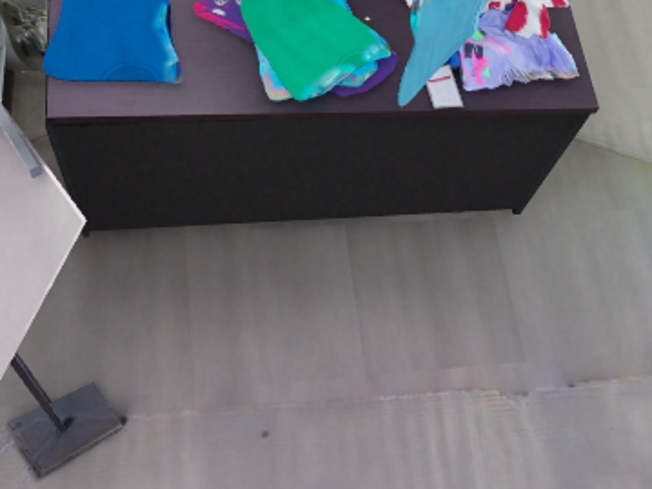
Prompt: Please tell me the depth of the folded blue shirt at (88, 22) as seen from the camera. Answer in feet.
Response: Roughly 6.7 feet.

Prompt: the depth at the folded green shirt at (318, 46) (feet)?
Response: Roughly 6.7 feet.

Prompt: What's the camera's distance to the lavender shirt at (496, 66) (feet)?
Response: Roughly 6.8 feet.

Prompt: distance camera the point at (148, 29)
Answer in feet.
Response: Roughly 6.7 feet.

